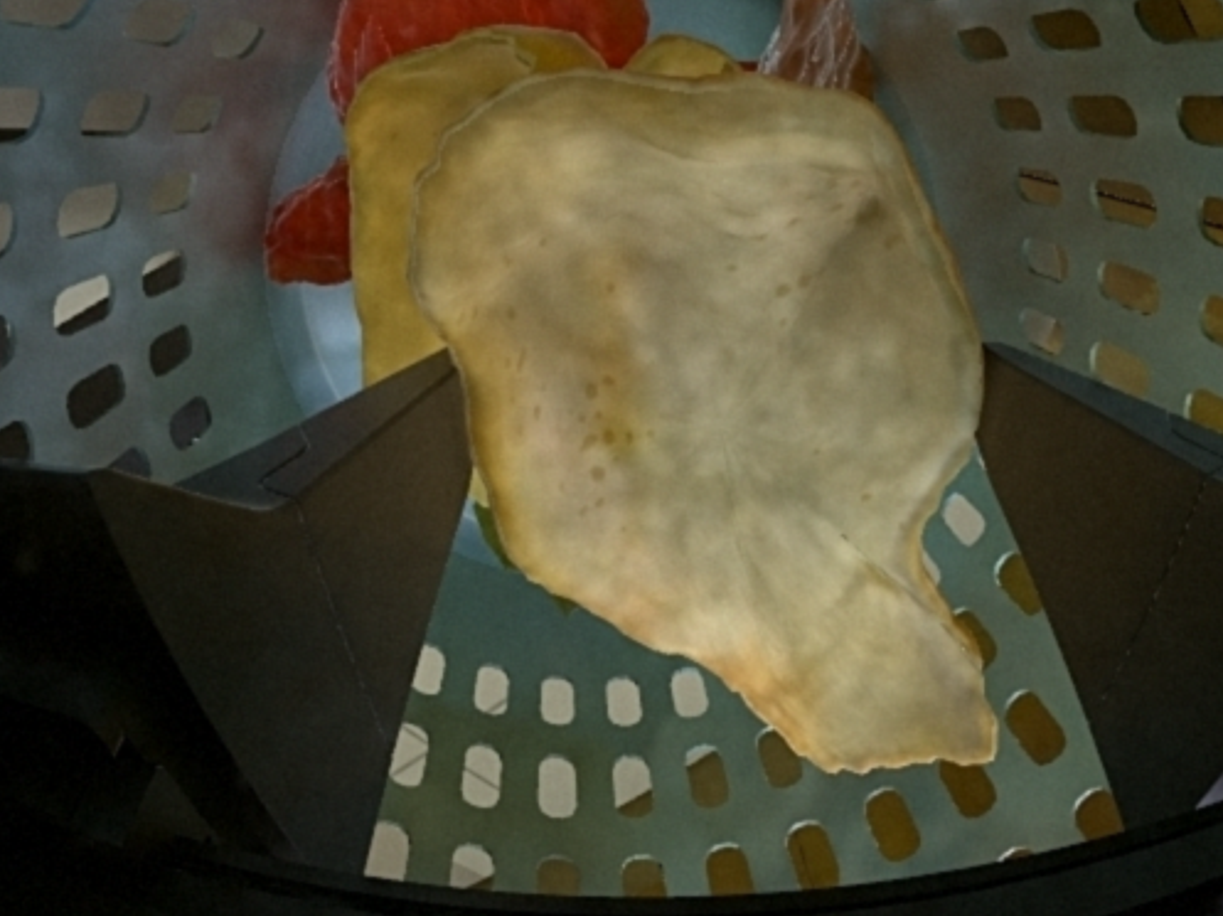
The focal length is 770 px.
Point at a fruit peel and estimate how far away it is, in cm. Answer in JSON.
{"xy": [628, 333], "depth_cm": 10.8}
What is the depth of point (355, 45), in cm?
14.7
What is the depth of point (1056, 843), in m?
0.121
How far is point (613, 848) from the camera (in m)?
0.155
